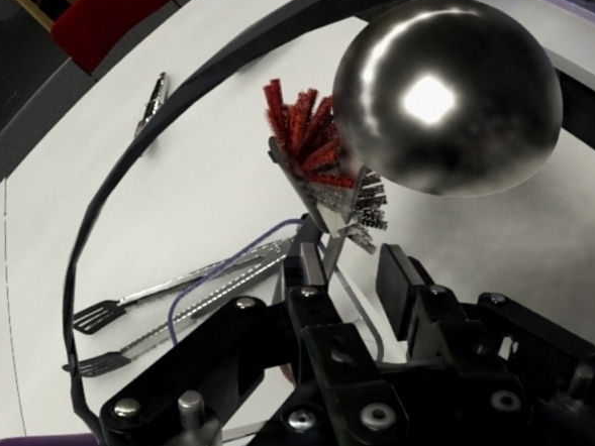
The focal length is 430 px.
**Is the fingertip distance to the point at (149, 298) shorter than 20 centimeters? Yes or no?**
no

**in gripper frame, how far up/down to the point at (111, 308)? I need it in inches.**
down 7.5

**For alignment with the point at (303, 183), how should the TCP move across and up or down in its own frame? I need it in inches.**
left 0.6, up 1.1

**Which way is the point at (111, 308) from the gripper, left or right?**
left

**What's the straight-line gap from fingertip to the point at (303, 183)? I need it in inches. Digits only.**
1.6

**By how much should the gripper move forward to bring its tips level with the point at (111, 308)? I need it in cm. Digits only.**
27.6

